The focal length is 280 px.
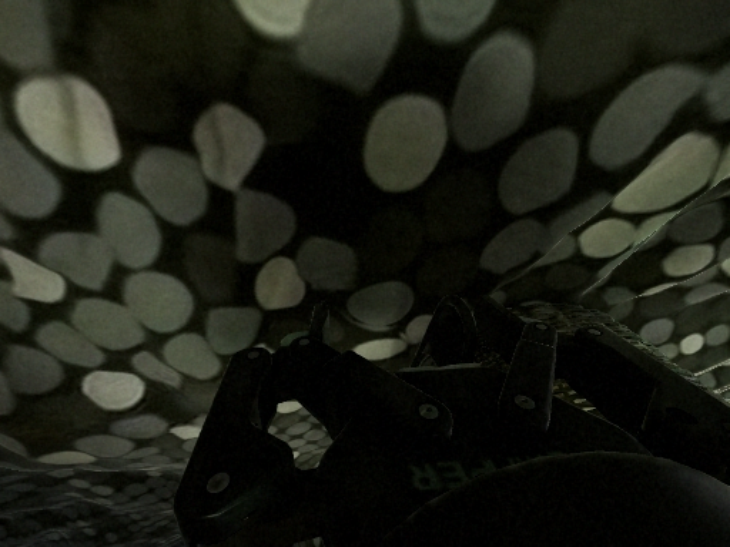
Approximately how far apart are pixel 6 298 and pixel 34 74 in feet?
0.48

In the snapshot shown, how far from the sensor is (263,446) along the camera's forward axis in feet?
0.22

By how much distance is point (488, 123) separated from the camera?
0.14 metres

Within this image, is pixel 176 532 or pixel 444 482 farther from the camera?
pixel 176 532

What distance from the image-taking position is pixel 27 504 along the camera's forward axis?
37.6 cm

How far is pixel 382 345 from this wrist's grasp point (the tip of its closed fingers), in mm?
65

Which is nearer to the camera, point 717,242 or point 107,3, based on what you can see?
point 107,3

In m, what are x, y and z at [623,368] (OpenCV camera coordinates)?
(0.090, 0.033, 0.096)

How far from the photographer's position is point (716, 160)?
0.458ft

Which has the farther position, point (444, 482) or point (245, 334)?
point (245, 334)

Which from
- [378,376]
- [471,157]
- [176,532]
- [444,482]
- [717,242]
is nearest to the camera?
[444,482]

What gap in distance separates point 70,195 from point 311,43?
0.15 metres

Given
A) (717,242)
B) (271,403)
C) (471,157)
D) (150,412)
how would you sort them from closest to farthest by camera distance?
(271,403) < (471,157) < (717,242) < (150,412)

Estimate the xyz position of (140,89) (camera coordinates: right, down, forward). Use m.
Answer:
(-0.103, -0.084, 0.126)

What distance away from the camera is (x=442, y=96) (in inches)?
4.74

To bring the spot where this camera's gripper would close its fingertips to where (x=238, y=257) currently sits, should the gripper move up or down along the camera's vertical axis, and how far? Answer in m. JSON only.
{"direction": "up", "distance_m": 0.029}

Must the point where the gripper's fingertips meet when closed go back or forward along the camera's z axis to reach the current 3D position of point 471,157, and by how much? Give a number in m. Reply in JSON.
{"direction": "back", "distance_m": 0.027}

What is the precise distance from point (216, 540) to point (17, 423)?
30.8 centimetres

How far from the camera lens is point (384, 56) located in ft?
0.36

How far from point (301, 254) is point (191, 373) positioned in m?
0.13

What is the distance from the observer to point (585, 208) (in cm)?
15.6

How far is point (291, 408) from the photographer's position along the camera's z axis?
0.907ft

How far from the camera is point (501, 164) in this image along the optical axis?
148mm

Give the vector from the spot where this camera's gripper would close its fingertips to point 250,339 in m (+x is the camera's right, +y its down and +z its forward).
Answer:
(-0.108, 0.031, 0.038)

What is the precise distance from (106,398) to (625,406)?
335mm

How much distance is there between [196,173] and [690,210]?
314 mm

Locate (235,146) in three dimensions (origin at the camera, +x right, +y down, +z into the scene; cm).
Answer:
(-6.8, -6.7, 14.4)
